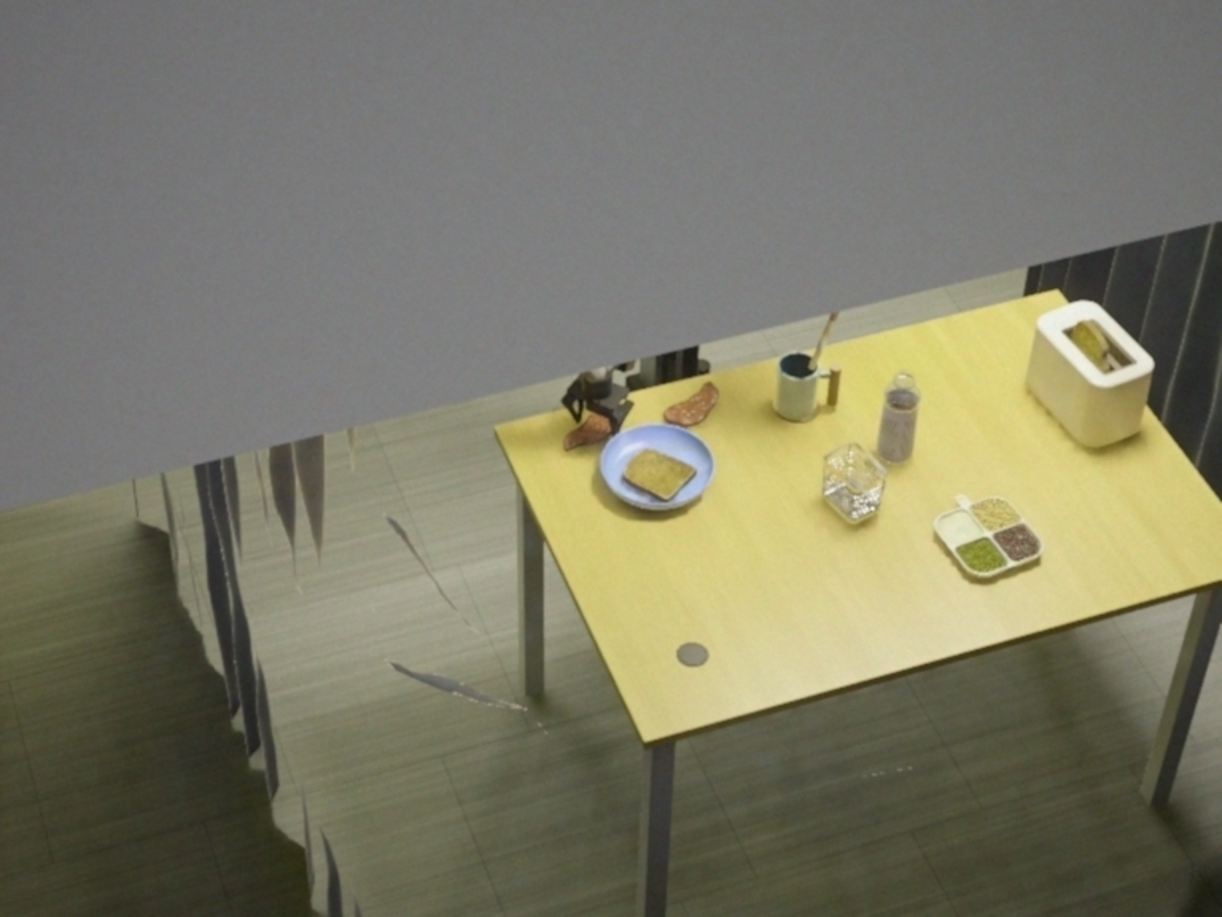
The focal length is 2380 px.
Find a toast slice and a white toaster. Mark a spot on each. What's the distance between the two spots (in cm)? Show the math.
Toast slice: pixel (661, 475), depth ≈ 437.4 cm
White toaster: pixel (1120, 390), depth ≈ 437.6 cm
Difference across the image ≈ 85.9 cm
Depth difference = 437.6 - 437.4 = 0.2 cm
Distance = √(difference across the image² + depth difference²) = √(85.9² + 0.2²) = 85.9 cm
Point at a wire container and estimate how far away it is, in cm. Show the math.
Position in the image: (853, 505)
Edge pixels: (825, 454), (879, 508)
Apparent size = √((879 - 825)² + (508 - 454)²) = 76 px
Physical size ≈ 13.9 cm
Distance = focal length · physical size / apparent size = 2380 · 13.9 / 76 = 435.3 cm
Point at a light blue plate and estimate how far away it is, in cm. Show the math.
Position in the image: (669, 440)
Edge pixels: (600, 466), (714, 466)
Apparent size = 714 - 600 = 114 px
Physical size ≈ 21.0 cm
Distance = focal length · physical size / apparent size = 2380 · 21.0 / 114 = 438.4 cm
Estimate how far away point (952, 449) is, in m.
4.463
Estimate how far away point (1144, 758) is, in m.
4.871
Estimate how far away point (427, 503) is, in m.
5.349
